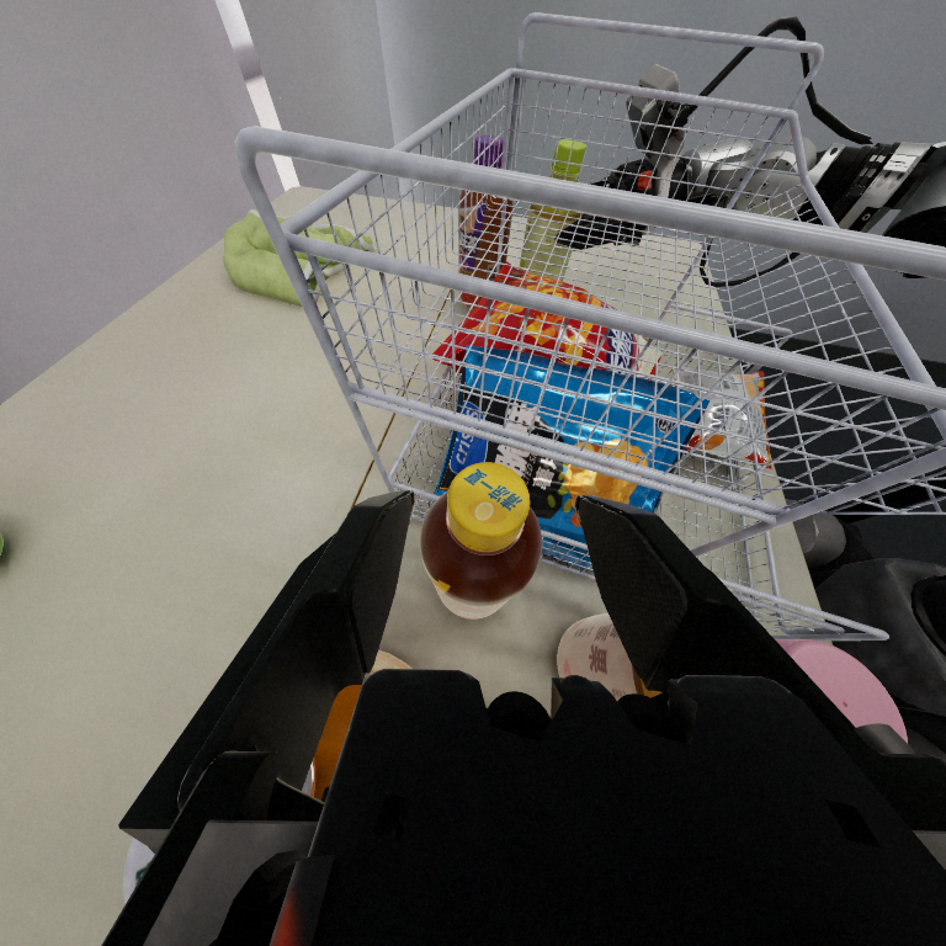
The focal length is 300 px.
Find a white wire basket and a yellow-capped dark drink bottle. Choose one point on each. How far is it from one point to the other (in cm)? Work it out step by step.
White wire basket: at (483, 180), depth ≈ 5.7 cm
Yellow-capped dark drink bottle: at (469, 596), depth ≈ 12.6 cm
Gap in the image plane ≈ 10.7 cm
Depth gap = 12.6 - 5.7 = 6.9 cm
Distance = √(gap in the image plane² + depth gap²) = √(10.7² + 6.9²) = 12.7 cm
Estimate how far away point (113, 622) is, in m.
0.223
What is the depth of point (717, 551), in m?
0.267
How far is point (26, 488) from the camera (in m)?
0.271
